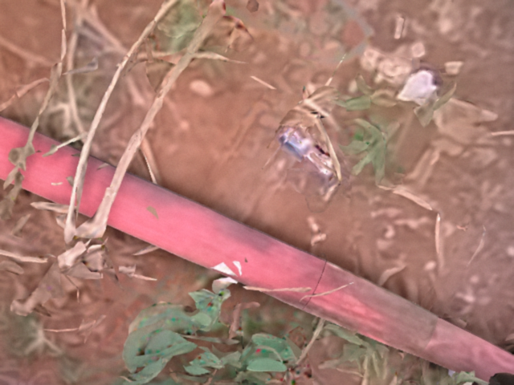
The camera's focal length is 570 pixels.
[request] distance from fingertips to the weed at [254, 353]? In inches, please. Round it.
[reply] 12 inches
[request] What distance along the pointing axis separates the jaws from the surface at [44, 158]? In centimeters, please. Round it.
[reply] 28 centimeters
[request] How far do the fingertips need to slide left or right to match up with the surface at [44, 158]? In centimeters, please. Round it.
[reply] left: 13 centimeters
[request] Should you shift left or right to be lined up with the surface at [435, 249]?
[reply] right
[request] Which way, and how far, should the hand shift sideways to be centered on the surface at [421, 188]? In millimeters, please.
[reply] right: 136 millimeters
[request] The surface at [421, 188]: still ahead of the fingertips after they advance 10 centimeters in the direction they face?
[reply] yes
